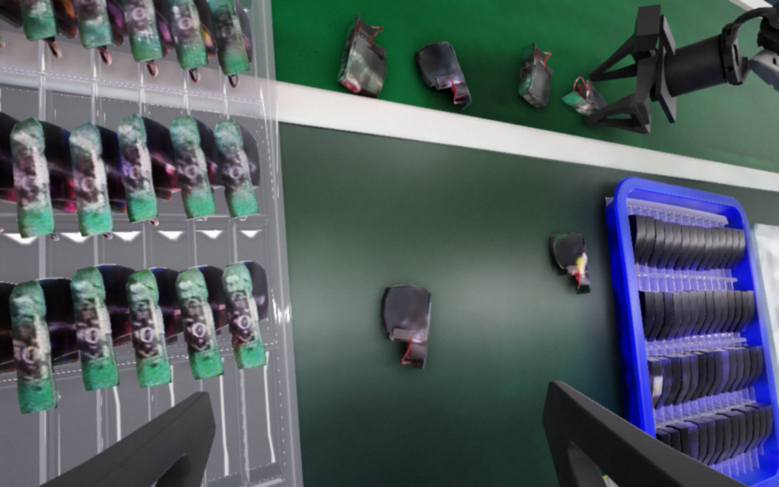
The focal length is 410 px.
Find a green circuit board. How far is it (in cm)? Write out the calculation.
Position in the image: (55, 319)
Opposite edges: (37, 279), (52, 408)
Size in pixels = sqrt((52 - 37)^2 + (408 - 279)^2) = 130 px
True size: about 7.6 cm
Depth = focal length * true size / size in pixels = 410 * 7.6 / 130 = 24.0 cm
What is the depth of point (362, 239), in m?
0.40
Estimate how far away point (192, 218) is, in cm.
29.0
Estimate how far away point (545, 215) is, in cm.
52.4
